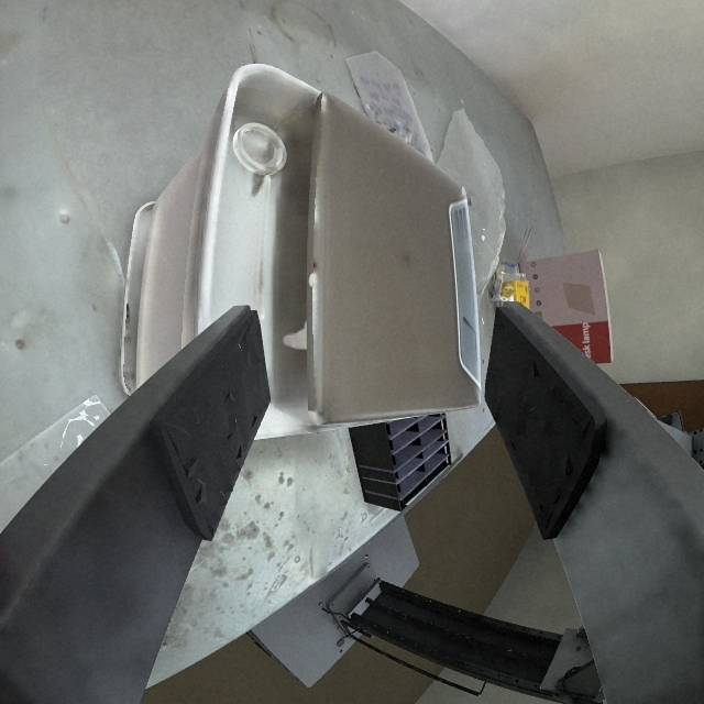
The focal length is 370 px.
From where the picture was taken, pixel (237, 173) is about 5.6 inches away.
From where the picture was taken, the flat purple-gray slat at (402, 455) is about 14.5 inches away.
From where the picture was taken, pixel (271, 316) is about 6.1 inches away.
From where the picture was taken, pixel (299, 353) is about 6.5 inches away.
